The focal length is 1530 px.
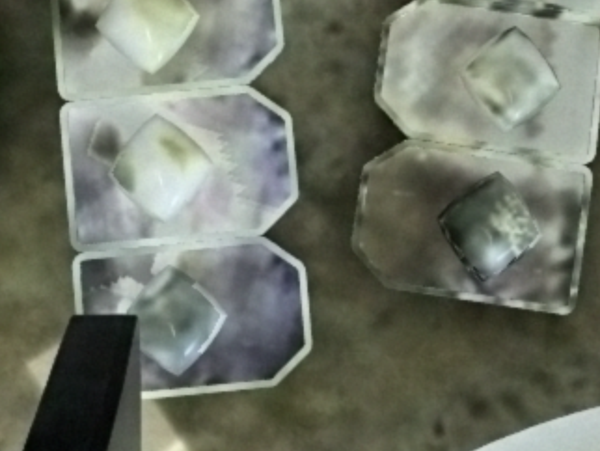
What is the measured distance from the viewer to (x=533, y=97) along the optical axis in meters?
0.287

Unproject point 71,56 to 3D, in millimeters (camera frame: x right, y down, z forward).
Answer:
(-44, -33, 295)

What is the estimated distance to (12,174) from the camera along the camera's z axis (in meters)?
0.296

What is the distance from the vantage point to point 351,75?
29.6 centimetres

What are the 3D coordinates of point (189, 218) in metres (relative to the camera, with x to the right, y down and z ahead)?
(-0.021, -0.001, 0.295)

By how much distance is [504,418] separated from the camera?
29.6 centimetres

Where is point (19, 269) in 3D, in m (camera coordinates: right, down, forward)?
(-0.054, 0.008, 0.296)

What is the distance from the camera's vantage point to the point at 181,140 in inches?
11.49

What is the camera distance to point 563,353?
0.296 meters

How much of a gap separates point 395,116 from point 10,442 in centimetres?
9.7

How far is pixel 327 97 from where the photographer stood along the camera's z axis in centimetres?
29.6

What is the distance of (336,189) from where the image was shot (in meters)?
0.296

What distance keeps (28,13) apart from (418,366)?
10.2 cm

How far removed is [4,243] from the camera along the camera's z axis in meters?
0.296
